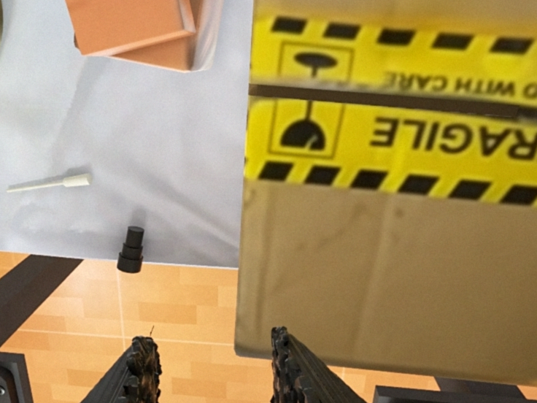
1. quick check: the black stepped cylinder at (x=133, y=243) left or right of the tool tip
left
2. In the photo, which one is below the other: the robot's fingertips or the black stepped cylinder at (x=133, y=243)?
the robot's fingertips
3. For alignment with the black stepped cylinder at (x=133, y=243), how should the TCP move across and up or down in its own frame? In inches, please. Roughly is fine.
2 to the left, 3 down
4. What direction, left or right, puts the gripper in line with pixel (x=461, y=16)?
right
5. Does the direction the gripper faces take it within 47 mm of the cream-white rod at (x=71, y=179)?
no
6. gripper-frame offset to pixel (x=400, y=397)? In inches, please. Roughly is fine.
6 to the right, 7 down, 6 forward
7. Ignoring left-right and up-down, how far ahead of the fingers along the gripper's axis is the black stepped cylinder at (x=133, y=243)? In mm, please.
190
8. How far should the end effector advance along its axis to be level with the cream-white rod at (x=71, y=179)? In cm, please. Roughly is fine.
21
